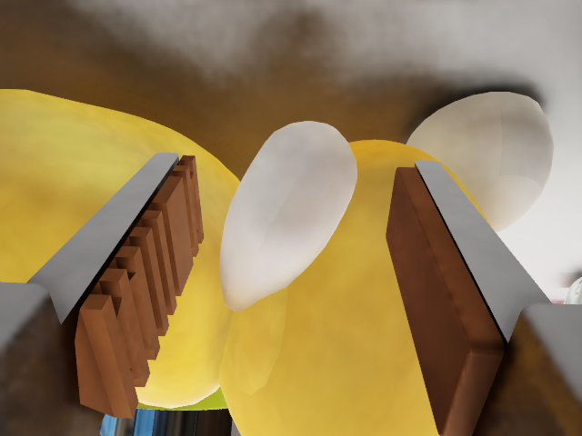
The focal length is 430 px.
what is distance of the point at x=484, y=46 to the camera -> 0.09 meters from the camera.
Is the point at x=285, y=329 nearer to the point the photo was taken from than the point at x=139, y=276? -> no
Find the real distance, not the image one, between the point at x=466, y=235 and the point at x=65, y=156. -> approx 0.07 meters
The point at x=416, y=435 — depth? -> About 0.09 meters.
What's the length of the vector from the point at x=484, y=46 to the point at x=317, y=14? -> Best guess: 0.04 meters.
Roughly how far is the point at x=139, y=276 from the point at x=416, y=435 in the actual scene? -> Just about 0.08 meters.
